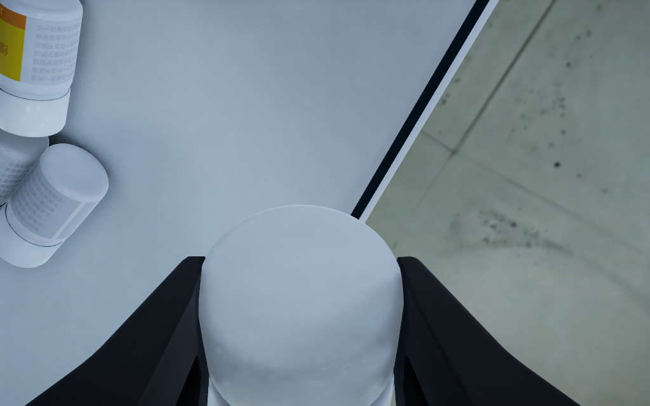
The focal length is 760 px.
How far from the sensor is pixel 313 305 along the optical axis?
0.10 meters

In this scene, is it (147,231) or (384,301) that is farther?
(147,231)

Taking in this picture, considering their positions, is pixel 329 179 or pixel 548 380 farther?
pixel 548 380

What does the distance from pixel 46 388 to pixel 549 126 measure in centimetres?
76.2

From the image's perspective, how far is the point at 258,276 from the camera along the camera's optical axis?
0.345ft

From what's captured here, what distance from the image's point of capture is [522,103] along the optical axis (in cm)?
98.7

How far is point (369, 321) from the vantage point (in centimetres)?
10.1

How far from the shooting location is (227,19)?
0.952 feet

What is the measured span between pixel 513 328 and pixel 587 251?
169 millimetres

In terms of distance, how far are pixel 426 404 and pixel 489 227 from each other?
1.00 m

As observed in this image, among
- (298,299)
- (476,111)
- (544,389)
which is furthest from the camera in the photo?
(476,111)

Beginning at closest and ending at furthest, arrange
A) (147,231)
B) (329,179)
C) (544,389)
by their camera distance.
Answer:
(544,389), (329,179), (147,231)

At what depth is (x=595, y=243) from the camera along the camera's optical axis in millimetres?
1061

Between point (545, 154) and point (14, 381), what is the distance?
77.6 cm

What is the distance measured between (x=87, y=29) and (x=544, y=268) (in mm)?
905

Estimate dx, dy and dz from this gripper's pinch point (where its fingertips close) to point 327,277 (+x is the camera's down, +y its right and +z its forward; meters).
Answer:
(-0.003, 0.004, -0.011)

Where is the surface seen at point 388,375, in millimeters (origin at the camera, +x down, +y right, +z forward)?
(25, 9, 111)

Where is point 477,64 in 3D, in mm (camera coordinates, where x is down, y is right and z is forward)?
(-177, 195, 974)

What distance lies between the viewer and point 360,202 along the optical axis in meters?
0.32

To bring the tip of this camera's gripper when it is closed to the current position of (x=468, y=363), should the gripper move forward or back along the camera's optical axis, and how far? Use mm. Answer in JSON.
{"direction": "back", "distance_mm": 38}

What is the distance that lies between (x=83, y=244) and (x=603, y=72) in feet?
2.53

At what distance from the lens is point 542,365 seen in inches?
46.25

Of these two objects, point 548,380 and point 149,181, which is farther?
point 548,380

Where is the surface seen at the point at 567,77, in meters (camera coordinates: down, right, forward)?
(-0.159, 0.306, 0.960)

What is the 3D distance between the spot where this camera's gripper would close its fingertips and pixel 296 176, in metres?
0.20

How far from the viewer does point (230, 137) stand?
313mm

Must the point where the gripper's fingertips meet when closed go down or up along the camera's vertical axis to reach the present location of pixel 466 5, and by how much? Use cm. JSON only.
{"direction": "up", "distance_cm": 8.3}
